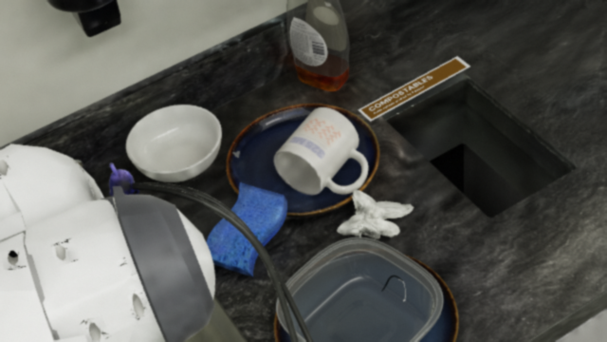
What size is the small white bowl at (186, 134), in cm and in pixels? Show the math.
Real span: about 14.0 cm
Edge pixels: (126, 143), (220, 143)
Span in the image = 220 - 126 = 94 px
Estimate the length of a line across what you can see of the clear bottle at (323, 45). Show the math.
Real span: about 9.2 cm
Edge pixels: (290, 45), (349, 45)
Span in the image = 349 - 290 = 59 px
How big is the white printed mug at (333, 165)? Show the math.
Real span: about 11.6 cm
Edge pixels: (295, 131), (359, 188)
Span in the image = sqrt((359 - 295)^2 + (188 - 131)^2) = 86 px
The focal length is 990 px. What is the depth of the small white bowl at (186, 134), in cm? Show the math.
Depth = focal length * real span / span in the image = 990 * 14.0 / 94 = 147.4 cm
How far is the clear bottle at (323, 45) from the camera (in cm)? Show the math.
Depth = focal length * real span / span in the image = 990 * 9.2 / 59 = 154.4 cm
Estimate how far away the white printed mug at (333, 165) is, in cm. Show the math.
Depth = focal length * real span / span in the image = 990 * 11.6 / 86 = 133.5 cm
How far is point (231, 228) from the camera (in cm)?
130.6
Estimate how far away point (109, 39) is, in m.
1.368
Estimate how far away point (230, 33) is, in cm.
148.0
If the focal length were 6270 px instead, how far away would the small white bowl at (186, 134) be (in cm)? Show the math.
Depth = focal length * real span / span in the image = 6270 * 14.0 / 94 = 933.8 cm
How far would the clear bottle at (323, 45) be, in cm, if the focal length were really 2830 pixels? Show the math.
Depth = focal length * real span / span in the image = 2830 * 9.2 / 59 = 441.3 cm
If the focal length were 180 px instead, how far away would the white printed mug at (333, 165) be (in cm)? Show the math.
Depth = focal length * real span / span in the image = 180 * 11.6 / 86 = 24.3 cm
